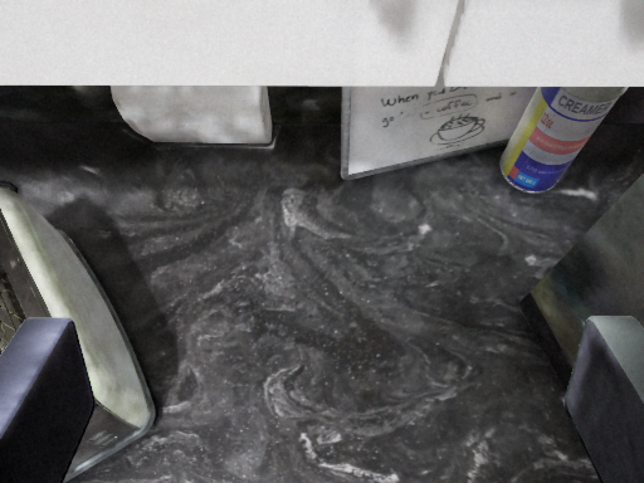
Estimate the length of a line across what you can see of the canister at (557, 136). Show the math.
Physical span ≈ 7.5 cm
Endpoints: (524, 112), (579, 152)
Span in the image = √((579 - 524)² + (152 - 112)²) = 68 px
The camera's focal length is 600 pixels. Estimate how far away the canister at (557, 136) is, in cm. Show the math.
Depth = focal length · physical span / span in the image = 600 · 7.5 / 68 = 66.2 cm
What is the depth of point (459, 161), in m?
0.756
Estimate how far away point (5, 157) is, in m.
0.754
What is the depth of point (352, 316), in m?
0.673
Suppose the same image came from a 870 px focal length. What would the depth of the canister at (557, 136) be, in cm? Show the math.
Depth = focal length · physical span / span in the image = 870 · 7.5 / 68 = 96.0 cm
